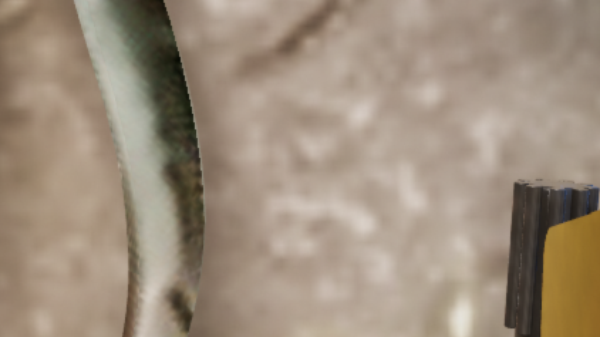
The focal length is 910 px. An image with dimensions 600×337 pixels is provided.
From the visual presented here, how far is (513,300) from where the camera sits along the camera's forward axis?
12.2 centimetres

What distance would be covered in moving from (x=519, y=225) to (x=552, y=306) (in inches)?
1.24

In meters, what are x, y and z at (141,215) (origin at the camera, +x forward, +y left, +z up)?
(0.138, 0.024, -0.007)

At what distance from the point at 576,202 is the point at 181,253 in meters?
0.058

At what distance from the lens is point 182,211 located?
0.136 metres

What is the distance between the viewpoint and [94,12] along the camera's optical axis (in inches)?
5.35

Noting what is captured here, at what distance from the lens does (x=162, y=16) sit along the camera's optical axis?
135mm

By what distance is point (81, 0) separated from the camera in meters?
0.138

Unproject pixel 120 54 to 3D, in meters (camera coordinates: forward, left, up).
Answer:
(0.135, 0.026, 0.017)

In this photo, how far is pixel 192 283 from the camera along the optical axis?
0.139 m

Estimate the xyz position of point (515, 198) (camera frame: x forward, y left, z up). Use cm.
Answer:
(12.1, -2.9, -0.4)

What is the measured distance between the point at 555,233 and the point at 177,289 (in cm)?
6.7

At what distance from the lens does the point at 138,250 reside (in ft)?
0.459

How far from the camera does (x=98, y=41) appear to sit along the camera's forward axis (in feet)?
0.448

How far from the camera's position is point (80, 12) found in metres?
0.140
